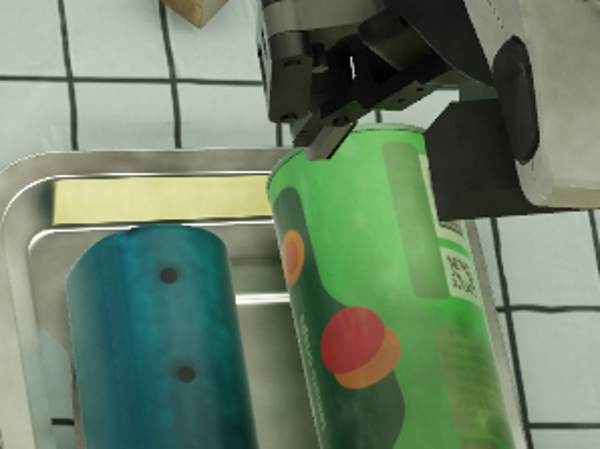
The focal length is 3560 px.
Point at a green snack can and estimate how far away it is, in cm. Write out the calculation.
Location: (355, 282)
Opposite edges: (312, 414), (498, 375)
Apparent size = √((498 − 312)² + (414 − 375)²) = 190 px
True size ≈ 6.4 cm
Depth = focal length × true size ÷ apparent size = 3560 × 6.4 ÷ 190 = 119.9 cm
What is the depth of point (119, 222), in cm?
125.9
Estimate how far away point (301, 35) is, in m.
1.00
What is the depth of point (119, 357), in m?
1.20
